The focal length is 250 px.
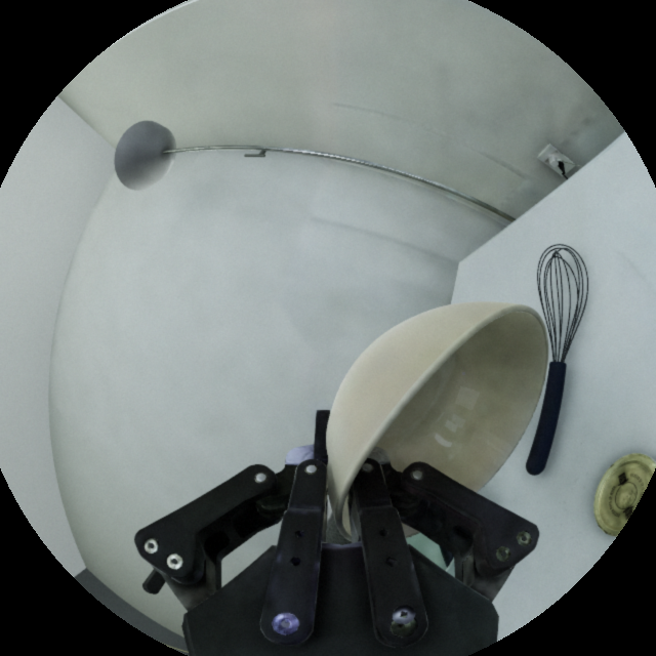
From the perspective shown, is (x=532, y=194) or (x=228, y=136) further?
(x=228, y=136)

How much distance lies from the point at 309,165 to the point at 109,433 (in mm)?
1630

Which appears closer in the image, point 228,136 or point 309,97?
point 309,97

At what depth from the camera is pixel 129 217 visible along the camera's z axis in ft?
3.012

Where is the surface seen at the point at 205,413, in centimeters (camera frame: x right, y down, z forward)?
(-46.9, 32.8, 82.3)

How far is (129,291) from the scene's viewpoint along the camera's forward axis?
34.67 inches

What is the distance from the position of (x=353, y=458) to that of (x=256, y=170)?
1.147m

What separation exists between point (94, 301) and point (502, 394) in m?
1.581

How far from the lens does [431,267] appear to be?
829 mm

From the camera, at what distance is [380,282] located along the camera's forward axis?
0.832 meters

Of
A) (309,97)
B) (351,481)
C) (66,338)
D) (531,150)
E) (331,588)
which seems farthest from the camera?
(66,338)

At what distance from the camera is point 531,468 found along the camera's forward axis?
0.159 metres

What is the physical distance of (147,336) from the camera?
0.858m

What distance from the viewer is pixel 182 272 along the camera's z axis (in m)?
0.871

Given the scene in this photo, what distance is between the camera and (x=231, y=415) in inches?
32.23

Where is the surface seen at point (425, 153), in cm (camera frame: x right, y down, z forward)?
(34.5, -61.6, 66.5)

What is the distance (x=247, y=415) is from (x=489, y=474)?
2.708 ft
